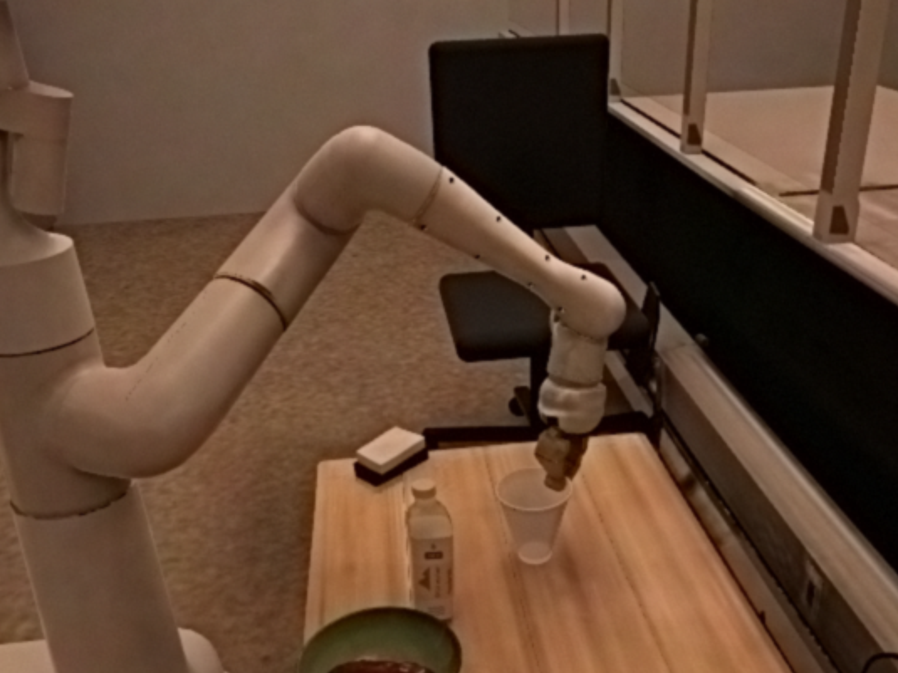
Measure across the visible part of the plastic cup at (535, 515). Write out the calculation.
True size ≈ 9.2 cm
Edge pixels: (500, 504), (560, 523)
Apparent size = sqrt((560 - 500)^2 + (523 - 504)^2) = 63 px
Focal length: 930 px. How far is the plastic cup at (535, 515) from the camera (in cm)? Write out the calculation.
Depth = focal length * true size / apparent size = 930 * 9.2 / 63 = 135.8 cm
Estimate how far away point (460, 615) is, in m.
1.299
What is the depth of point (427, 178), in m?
1.155
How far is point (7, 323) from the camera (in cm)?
104.1
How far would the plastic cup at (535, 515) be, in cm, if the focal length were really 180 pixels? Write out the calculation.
Depth = focal length * true size / apparent size = 180 * 9.2 / 63 = 26.3 cm
